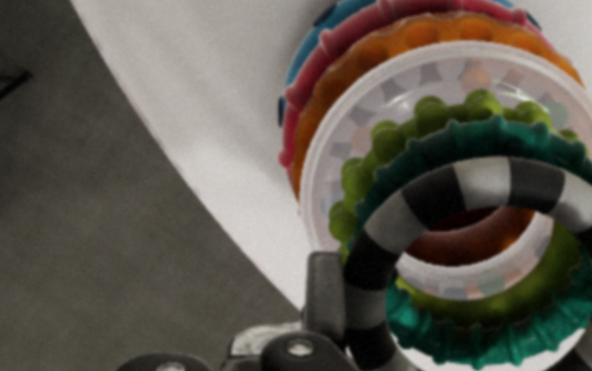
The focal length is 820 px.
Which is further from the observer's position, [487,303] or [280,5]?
[280,5]

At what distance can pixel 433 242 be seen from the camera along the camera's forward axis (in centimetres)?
23.9

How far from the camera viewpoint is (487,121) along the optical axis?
0.176 meters

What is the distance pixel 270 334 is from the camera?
0.136 metres

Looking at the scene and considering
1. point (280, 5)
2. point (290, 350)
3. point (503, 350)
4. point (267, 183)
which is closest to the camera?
point (290, 350)

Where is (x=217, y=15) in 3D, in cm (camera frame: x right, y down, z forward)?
(-2.8, -6.0, 28.8)

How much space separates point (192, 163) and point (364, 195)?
131 millimetres

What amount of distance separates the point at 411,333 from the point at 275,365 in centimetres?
8.1

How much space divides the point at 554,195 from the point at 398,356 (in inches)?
1.78

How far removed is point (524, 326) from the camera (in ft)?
0.636

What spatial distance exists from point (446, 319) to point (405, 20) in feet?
0.259

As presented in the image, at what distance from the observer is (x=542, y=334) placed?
19.0 cm

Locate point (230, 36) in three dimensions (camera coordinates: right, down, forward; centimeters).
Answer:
(-2.3, -5.3, 29.0)

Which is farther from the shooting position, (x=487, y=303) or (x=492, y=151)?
(x=487, y=303)

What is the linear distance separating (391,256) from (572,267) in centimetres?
6.1

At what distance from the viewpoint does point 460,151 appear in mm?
173

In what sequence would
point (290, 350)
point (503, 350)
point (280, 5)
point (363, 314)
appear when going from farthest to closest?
1. point (280, 5)
2. point (503, 350)
3. point (363, 314)
4. point (290, 350)

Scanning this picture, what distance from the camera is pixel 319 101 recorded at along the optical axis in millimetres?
221

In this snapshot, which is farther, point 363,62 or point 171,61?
point 171,61

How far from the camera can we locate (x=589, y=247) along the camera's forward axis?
0.154 m

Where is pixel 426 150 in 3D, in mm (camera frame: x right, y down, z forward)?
(28, -8, 176)

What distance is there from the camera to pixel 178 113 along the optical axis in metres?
0.302

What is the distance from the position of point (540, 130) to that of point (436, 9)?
0.072 metres
